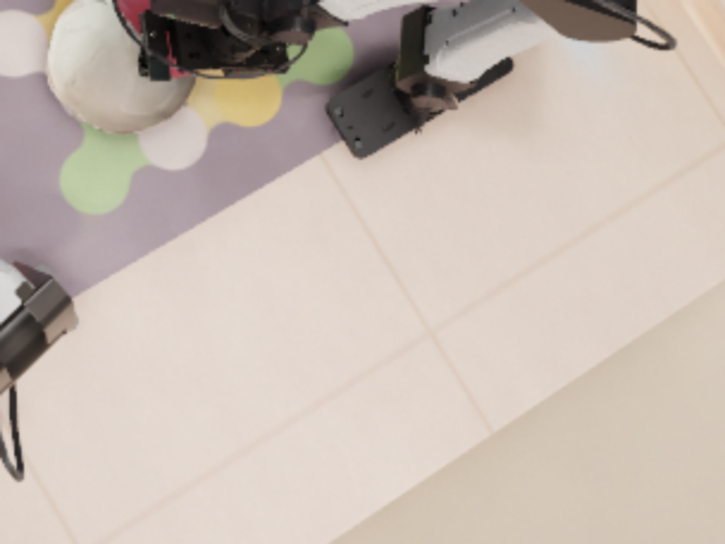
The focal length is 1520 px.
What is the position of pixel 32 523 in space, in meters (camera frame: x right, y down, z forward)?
(-0.309, 0.235, 1.424)

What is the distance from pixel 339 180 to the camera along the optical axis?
5.055 ft

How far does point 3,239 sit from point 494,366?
1.660 ft

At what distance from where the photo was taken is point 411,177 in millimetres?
1559

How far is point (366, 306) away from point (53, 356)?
313 millimetres

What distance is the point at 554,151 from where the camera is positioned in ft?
5.25

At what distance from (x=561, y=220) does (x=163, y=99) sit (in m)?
0.43

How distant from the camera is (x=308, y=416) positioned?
1.50 m

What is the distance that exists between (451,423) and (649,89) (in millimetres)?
423

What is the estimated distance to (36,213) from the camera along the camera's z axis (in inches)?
57.61

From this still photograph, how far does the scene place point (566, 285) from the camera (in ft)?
5.19

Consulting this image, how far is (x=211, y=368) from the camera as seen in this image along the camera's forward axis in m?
1.48

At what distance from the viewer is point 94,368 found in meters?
1.46

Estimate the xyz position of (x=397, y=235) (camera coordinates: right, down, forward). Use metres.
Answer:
(0.035, -0.038, 1.547)

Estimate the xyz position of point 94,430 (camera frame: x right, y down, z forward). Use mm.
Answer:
(-256, 151, 1449)

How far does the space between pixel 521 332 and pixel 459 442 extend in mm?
130

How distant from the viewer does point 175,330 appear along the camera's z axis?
148.0 centimetres

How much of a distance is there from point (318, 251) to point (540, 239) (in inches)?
9.26
